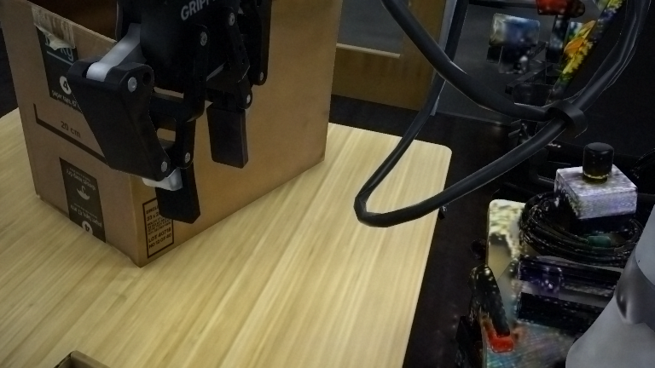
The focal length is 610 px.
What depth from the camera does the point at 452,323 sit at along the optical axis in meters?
1.769

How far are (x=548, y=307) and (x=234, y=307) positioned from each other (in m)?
0.336

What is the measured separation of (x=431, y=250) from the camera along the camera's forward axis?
2.048 metres

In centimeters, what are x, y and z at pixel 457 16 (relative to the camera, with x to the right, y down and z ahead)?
(5.3, -6.9, 24.8)

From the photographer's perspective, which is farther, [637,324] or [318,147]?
[318,147]

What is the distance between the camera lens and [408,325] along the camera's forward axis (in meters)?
0.637

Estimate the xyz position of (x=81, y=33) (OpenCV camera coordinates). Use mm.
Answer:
(-227, -139, 560)

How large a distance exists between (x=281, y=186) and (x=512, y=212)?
1.075 feet

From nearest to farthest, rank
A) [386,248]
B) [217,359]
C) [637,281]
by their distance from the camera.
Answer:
[637,281] < [217,359] < [386,248]

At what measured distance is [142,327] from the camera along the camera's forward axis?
1.991ft

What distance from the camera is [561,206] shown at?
77.6 centimetres

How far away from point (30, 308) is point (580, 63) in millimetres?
1406

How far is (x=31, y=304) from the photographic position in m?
0.621

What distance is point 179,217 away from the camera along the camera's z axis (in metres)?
0.323

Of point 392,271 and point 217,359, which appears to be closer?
point 217,359

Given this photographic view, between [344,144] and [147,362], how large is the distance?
0.485 m

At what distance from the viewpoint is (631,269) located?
49.0cm
